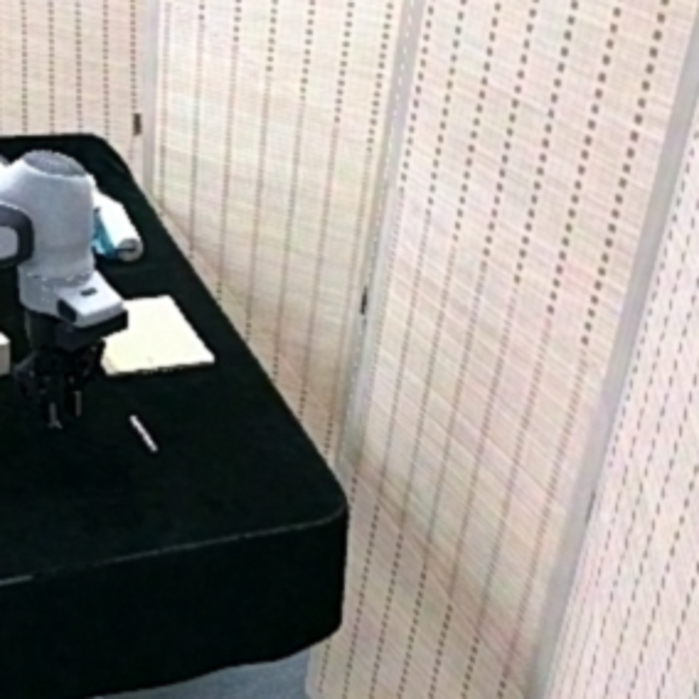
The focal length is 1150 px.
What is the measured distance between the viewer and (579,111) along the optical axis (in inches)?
50.33

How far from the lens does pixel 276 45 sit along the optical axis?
213.2 centimetres

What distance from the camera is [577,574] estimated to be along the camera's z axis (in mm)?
1394

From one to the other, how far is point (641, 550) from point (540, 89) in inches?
21.57

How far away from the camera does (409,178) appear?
157.5 cm

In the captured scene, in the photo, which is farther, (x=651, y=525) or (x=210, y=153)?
(x=210, y=153)

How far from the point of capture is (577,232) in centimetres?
131.1

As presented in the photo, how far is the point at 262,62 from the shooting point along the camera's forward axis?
2155 mm

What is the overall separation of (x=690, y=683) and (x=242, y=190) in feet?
5.204

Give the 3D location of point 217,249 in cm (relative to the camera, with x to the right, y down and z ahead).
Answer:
(-26.8, -20.3, 236.0)

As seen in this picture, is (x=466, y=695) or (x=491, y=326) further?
(x=466, y=695)

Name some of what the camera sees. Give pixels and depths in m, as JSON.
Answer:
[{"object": "folding screen", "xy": [500, 284], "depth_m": 1.443}]

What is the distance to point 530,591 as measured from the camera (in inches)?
58.77

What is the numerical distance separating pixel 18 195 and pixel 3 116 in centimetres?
174.8

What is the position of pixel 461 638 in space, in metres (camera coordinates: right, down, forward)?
(0.163, 0.419, 1.645)

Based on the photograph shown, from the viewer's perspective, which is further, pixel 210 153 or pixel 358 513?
pixel 210 153

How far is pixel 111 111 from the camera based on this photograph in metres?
2.858

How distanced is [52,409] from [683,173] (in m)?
0.815
